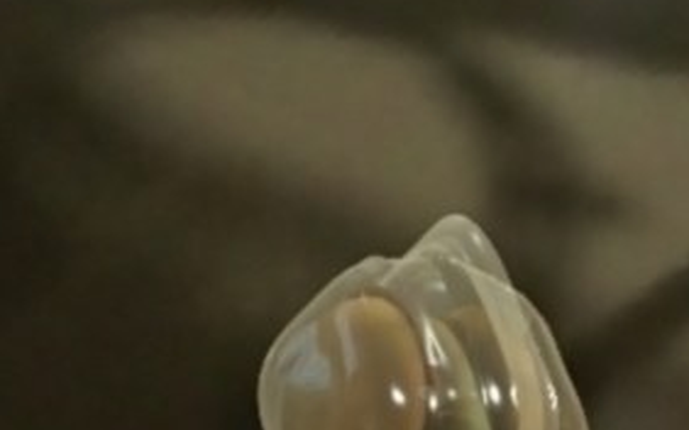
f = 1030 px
- distance from camera to the surface at (152, 113): 7.2 inches.
- camera range to the surface at (563, 13): 8.1 inches.
- the surface at (10, 287)-the surface at (568, 76) closer to camera: The surface at (10, 287).
- the surface at (477, 8) distance from lens: 8.1 inches.
